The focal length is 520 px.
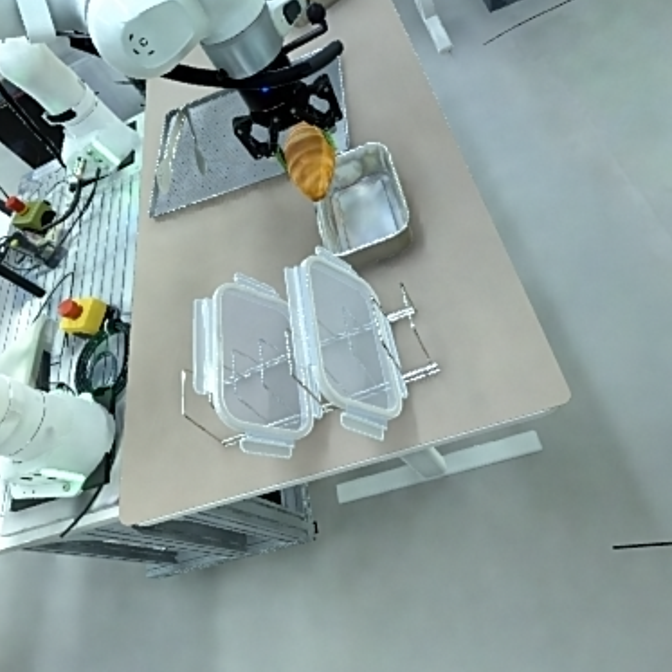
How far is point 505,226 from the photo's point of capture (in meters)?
1.662

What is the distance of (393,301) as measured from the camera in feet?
2.319

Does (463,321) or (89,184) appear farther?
(89,184)

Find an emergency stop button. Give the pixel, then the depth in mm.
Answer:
(85, 317), 1047 mm

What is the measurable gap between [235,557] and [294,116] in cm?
119.5

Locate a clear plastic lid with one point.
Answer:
(321, 339)

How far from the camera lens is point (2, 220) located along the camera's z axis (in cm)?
193.4

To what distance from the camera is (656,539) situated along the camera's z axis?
1204mm

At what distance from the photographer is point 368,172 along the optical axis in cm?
81.3

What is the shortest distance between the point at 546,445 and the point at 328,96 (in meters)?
1.069

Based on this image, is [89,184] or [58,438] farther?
[89,184]

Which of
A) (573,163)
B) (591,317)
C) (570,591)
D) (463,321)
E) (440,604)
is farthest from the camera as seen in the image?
(573,163)

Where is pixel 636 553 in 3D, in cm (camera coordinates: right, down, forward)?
(65.6, 46.6, 120.7)

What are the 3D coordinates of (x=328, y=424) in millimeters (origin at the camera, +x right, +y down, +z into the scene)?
(-10, 106, 669)

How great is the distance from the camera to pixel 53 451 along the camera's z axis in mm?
847

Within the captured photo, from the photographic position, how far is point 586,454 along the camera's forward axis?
131.8 centimetres

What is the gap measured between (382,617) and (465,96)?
1782 mm

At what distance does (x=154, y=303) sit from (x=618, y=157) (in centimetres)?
150.8

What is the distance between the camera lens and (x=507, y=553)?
1295 mm
